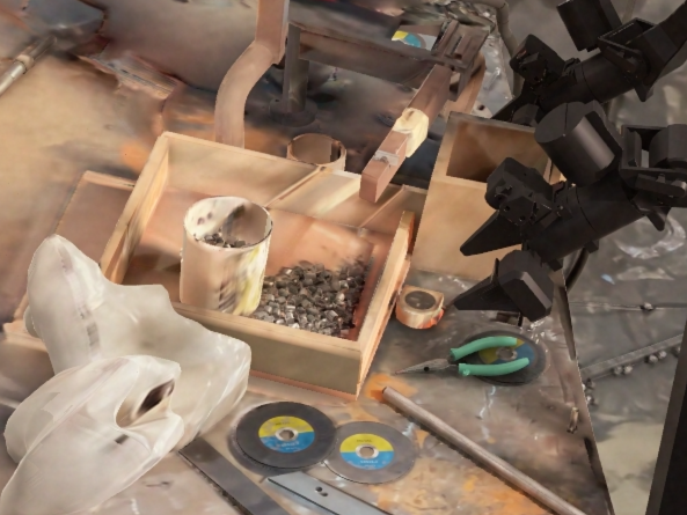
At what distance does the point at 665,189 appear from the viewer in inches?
94.97

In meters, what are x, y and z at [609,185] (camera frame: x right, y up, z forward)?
(0.252, 0.068, 2.450)

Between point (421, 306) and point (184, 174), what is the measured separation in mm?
349

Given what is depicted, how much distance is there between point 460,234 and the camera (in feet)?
9.756

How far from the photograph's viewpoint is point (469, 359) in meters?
2.888

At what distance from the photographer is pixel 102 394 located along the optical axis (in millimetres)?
2573

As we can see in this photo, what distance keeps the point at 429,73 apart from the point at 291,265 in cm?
29.0

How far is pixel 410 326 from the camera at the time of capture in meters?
2.928

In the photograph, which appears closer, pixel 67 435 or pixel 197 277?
pixel 67 435

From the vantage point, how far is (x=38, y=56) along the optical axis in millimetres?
3287

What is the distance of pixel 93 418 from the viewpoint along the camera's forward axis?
2.558 metres

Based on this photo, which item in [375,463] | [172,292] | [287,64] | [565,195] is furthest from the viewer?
[287,64]

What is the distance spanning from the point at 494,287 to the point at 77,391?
0.449 m

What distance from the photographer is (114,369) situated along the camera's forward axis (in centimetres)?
259.9

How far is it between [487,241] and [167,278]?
1.648 feet

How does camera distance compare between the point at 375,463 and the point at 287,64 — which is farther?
the point at 287,64

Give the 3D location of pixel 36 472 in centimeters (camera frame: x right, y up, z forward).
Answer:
(-30.4, -21.3, 257.0)
